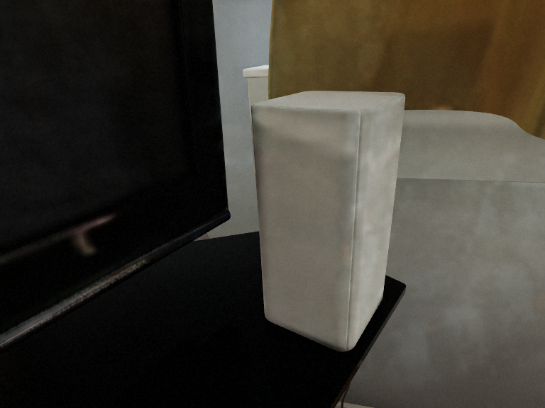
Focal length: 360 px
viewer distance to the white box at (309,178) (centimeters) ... 26
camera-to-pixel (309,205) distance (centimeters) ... 27
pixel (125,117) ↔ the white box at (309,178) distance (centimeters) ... 15
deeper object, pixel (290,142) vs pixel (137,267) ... pixel (137,267)
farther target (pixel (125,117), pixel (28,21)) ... pixel (125,117)
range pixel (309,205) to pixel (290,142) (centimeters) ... 5
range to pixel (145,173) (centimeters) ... 30
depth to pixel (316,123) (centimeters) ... 24
